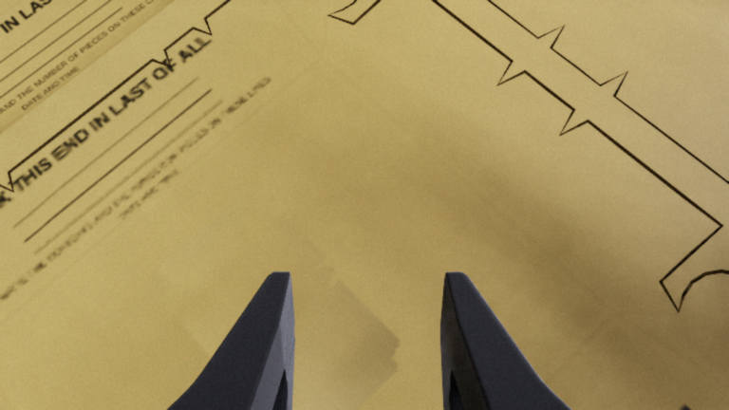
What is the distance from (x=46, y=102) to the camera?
0.937ft

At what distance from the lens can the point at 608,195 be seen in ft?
0.835

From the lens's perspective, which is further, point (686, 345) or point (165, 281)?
point (165, 281)

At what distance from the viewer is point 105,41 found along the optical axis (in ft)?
0.985

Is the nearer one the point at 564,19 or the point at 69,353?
the point at 69,353

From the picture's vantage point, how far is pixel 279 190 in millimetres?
265

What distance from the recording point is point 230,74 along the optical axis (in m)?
0.284

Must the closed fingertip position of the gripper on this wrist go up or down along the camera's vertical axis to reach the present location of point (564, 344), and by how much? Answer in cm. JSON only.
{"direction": "down", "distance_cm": 2.5}

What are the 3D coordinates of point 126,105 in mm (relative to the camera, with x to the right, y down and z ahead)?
(-82, -34, 283)

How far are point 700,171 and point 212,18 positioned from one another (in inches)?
6.79

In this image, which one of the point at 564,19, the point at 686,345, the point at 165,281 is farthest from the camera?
the point at 564,19

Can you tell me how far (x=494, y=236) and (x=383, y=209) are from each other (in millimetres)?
35

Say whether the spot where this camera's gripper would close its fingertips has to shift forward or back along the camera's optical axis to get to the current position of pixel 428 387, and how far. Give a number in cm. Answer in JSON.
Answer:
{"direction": "forward", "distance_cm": 10.5}

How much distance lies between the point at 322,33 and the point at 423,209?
0.076 m

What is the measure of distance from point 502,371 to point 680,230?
0.171 meters

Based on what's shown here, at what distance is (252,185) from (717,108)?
151 mm

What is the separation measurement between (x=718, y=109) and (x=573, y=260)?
0.231ft

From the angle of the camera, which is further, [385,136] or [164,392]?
[385,136]

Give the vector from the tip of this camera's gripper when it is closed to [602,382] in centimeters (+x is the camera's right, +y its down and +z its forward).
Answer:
(6.6, 3.5, 10.2)

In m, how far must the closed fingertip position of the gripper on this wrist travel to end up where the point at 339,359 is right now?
0.115

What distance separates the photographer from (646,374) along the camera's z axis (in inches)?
9.13

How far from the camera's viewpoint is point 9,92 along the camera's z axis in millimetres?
295

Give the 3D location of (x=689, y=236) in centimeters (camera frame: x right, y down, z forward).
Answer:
(9.7, 1.0, 24.7)

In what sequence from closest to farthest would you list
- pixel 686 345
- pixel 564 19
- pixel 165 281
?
1. pixel 686 345
2. pixel 165 281
3. pixel 564 19

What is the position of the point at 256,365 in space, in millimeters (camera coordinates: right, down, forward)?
(-13, 19, 98)

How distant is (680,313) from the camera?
0.781 feet

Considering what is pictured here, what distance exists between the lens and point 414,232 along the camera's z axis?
0.255 meters
